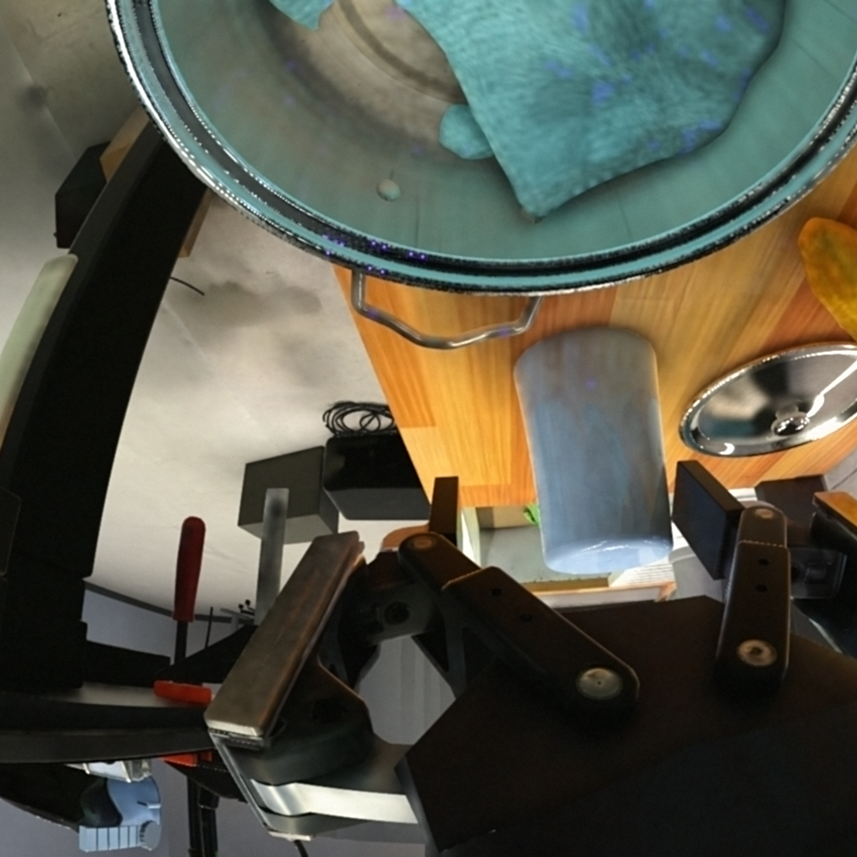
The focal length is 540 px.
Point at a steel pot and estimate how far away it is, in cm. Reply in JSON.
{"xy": [328, 93], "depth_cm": 7.9}
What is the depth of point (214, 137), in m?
0.061
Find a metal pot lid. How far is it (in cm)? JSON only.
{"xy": [736, 423], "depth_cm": 21.5}
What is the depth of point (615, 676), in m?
0.070
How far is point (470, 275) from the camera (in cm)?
8.9
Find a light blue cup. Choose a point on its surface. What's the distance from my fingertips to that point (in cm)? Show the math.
Where the fingertips would meet: pixel (567, 485), depth ~ 17.1 cm
Light blue cup: pixel (586, 408), depth ~ 15.1 cm
Ahead = object depth - fingertip depth = 15.1 - 17.1 = -2.0 cm
Right of the fingertips ~ 0.2 cm
Down from the fingertips ~ -2.4 cm
Distance = sqrt(ahead**2 + right**2 + down**2) = sqrt((-2.0)**2 + 0.2**2 + (-2.4)**2) = 3.1 cm
